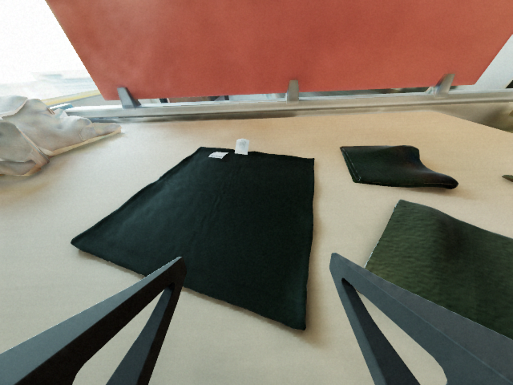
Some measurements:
### I'd like to know the vertical offset, gripper frame, from my fingers' line to the folded black towel at column 405, row 165. Answer in a sentence.
Moving 2.4 cm up aligns it.

### What translation, sideways and vertical only, points the jaws at pixel column 373, row 318? Answer in a sentence.
Move the gripper 10.9 cm to the right and 7.8 cm down.

### Would moving the gripper 14 cm in its pointing direction leave it still before the black towel at column 261, row 261?
no

### If the gripper were to line up with the folded black towel at column 405, row 165, would it shift left or right? Tell me briefly.
Right.

